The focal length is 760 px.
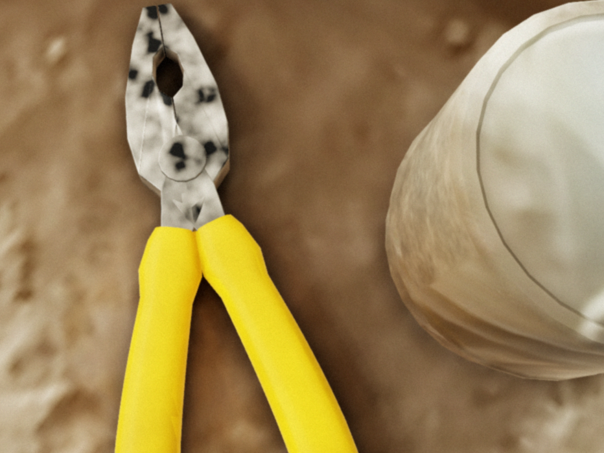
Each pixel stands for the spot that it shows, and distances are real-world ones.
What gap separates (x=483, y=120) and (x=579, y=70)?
2.2 centimetres

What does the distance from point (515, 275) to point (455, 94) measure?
0.04m

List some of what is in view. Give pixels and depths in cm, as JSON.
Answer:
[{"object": "yellow handled pliers", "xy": [197, 233], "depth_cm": 19.6}]

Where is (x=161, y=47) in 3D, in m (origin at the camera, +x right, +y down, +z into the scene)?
(-0.039, -0.049, 0.209)

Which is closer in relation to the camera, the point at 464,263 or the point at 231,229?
the point at 464,263

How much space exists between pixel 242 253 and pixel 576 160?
0.280ft

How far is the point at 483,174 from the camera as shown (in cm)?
13.9

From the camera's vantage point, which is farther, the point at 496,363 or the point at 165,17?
the point at 165,17

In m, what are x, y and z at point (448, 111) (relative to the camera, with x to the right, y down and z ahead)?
(0.029, -0.023, 0.150)

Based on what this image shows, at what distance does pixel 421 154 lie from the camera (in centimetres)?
16.5

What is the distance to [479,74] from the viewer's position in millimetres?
143

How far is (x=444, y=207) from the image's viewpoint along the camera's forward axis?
5.72 inches

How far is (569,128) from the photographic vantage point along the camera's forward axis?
0.471 feet

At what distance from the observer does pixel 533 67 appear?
0.15 metres

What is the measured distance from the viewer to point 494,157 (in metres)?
0.14

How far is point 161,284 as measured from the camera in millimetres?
190

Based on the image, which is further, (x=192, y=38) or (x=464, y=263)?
(x=192, y=38)

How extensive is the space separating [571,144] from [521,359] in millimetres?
47
